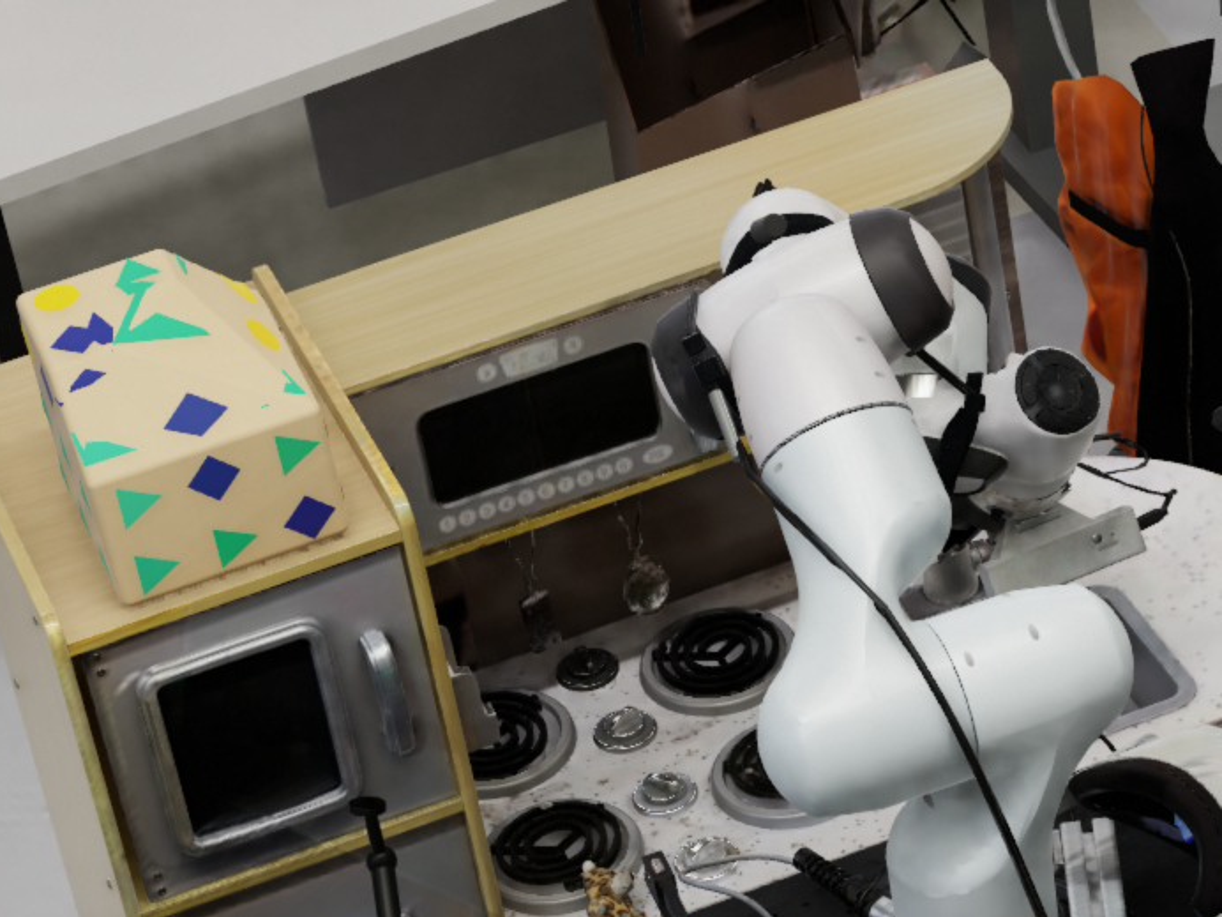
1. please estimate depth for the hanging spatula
Roughly 4.5 metres
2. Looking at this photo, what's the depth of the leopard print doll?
Roughly 4.3 metres
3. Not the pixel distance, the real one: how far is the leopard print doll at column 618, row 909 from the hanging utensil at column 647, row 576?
Roughly 0.4 metres
